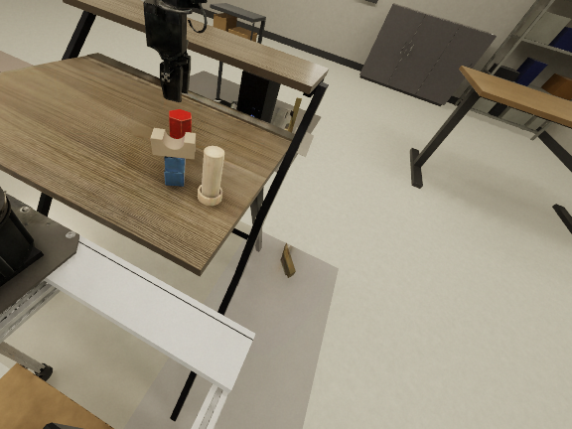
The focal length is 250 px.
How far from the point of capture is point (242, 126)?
0.595m

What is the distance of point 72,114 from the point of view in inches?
17.37

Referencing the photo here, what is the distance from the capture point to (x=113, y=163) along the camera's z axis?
15.29 inches

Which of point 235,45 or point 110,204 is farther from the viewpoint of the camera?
point 235,45

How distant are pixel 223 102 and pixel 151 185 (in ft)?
6.582

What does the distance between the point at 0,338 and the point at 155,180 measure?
26.5 cm

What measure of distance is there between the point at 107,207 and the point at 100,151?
0.140 m

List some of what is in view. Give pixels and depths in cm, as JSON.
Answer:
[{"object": "tall wooden cylinder", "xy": [211, 161], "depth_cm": 33.8}, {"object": "wooden arch block", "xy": [179, 150], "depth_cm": 35.2}]

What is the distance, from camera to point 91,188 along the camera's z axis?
34.1 centimetres

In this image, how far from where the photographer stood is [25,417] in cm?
50.0

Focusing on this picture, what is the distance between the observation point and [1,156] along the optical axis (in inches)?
12.87

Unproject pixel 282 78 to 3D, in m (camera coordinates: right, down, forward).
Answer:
(-0.015, -0.280, 0.518)

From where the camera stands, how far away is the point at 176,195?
384 millimetres

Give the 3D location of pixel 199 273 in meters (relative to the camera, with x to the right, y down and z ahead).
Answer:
(-0.120, 0.079, 0.317)

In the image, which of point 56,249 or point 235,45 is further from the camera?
point 235,45

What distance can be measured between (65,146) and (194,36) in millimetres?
378

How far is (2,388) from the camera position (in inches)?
20.23

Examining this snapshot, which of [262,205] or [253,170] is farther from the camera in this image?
[262,205]
